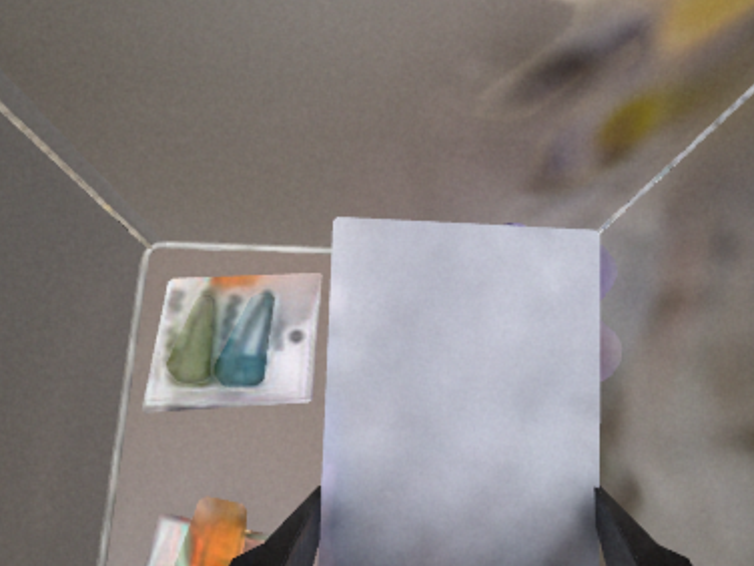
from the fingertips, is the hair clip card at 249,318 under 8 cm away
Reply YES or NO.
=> NO
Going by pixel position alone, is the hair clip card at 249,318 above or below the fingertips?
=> above
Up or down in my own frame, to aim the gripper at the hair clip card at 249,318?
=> up
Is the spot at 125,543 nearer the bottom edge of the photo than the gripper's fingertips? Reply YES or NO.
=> YES
